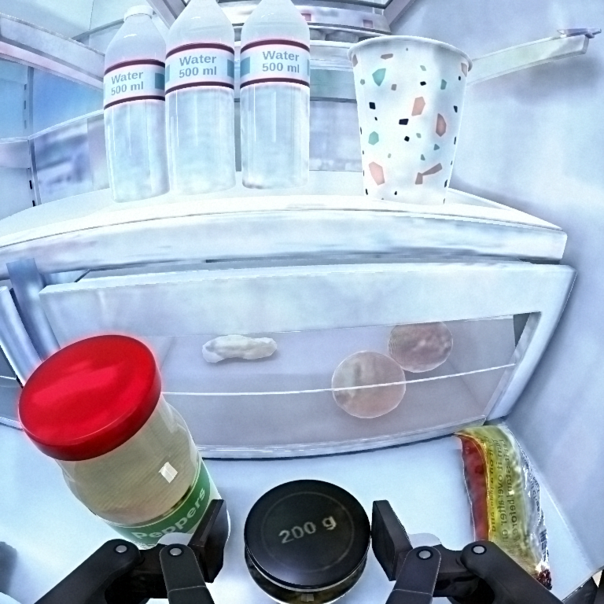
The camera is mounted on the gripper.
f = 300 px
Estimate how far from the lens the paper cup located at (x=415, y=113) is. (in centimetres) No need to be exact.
15 centimetres.
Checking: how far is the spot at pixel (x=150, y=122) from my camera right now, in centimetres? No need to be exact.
21 centimetres.
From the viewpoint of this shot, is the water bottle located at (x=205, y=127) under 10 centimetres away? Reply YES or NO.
NO.
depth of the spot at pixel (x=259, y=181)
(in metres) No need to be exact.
0.23 metres.
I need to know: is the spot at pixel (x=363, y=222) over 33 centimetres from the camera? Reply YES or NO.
NO.
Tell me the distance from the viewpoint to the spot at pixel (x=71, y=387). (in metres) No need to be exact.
0.09 metres.
